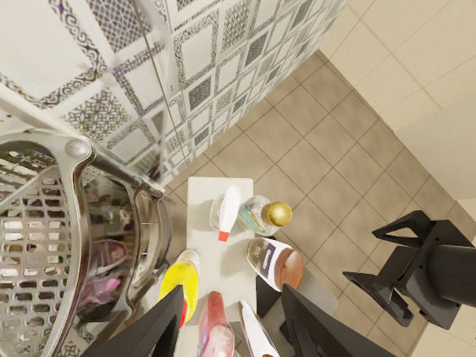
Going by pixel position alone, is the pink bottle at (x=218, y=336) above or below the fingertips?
below
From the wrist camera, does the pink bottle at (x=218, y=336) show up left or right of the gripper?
left
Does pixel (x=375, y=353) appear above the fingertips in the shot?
no
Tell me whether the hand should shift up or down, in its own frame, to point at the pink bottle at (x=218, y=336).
down
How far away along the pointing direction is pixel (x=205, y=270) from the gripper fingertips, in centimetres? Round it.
29 centimetres
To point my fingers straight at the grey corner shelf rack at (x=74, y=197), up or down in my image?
up
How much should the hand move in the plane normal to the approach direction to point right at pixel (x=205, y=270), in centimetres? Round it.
6 centimetres to the left, 22 centimetres down
